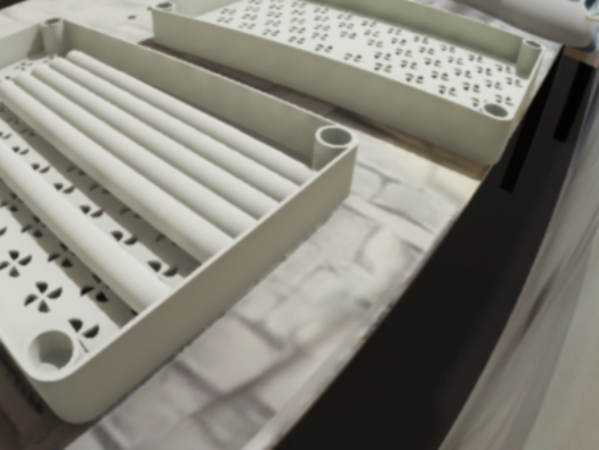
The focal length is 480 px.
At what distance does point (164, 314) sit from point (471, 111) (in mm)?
177

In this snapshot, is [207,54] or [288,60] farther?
[207,54]

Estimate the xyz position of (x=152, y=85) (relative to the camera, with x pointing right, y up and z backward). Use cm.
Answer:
(-8.8, 8.4, -27.0)

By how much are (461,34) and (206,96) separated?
226mm

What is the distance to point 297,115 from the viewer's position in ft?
0.704

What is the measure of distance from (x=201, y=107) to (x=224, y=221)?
10.6cm

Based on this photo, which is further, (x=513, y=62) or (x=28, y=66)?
(x=513, y=62)

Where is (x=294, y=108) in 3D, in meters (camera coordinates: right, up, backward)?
(-0.002, 0.053, -0.213)

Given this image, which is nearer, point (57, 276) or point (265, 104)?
point (57, 276)

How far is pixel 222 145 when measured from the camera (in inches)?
8.07

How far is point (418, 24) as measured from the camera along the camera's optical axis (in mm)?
367

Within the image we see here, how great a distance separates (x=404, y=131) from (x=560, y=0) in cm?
29.9

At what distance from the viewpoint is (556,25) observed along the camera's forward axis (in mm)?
399

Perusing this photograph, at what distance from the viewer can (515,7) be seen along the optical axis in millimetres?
416

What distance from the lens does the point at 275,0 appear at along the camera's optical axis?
0.403 metres

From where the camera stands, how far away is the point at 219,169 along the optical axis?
193 mm

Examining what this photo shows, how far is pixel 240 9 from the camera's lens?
37.9cm
